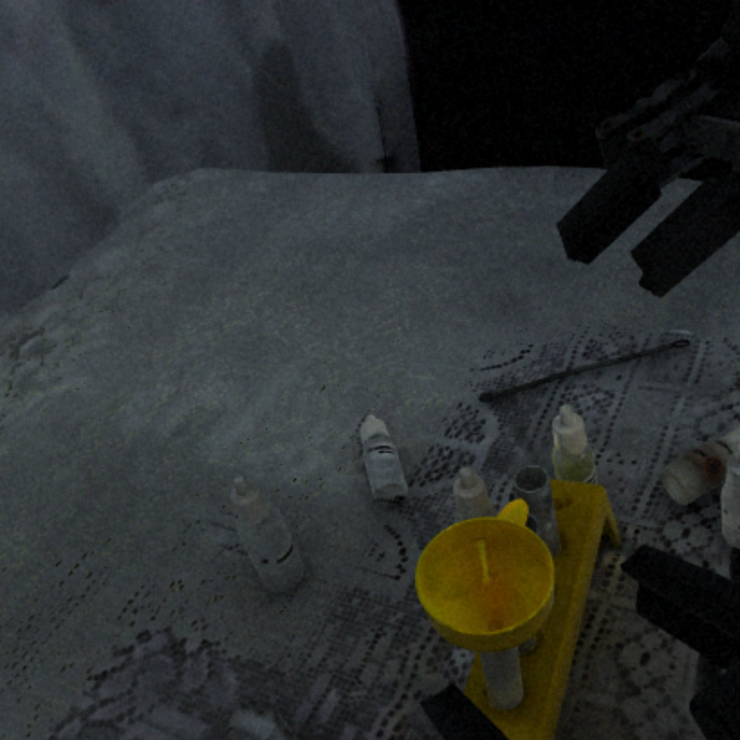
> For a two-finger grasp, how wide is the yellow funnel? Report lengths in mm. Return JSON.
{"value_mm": 53}
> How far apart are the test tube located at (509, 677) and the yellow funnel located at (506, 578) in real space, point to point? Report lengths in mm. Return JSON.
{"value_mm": 45}
